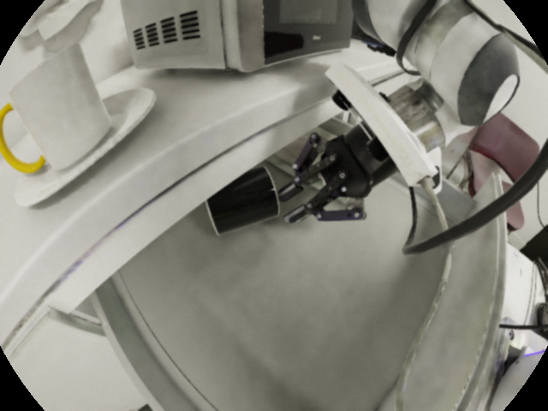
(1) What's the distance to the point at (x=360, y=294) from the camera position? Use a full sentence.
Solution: The image puts the point at (x=360, y=294) at a depth of 25.9 cm.
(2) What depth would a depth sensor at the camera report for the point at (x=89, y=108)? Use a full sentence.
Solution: The point at (x=89, y=108) lies at roughly 12.0 cm from the camera.
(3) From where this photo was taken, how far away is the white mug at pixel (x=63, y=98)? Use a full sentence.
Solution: Measured from the camera, the white mug at pixel (x=63, y=98) is 9.1 cm away.
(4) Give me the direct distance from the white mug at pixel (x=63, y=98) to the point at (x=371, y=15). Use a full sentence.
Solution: Measured in 3D, the distance from the white mug at pixel (x=63, y=98) to the point at (x=371, y=15) is 27.5 cm.
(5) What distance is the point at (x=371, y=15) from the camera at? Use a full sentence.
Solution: From the viewpoint of this photo, the point at (x=371, y=15) is 12.8 cm away.
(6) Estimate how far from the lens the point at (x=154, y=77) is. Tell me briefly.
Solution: The depth of the point at (x=154, y=77) is 28.8 cm.
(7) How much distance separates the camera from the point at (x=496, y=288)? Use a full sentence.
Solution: From where the picture was taken, the point at (x=496, y=288) is about 12.6 cm away.
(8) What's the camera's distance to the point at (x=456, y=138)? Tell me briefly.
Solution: The point at (x=456, y=138) is at a depth of 106.9 cm.
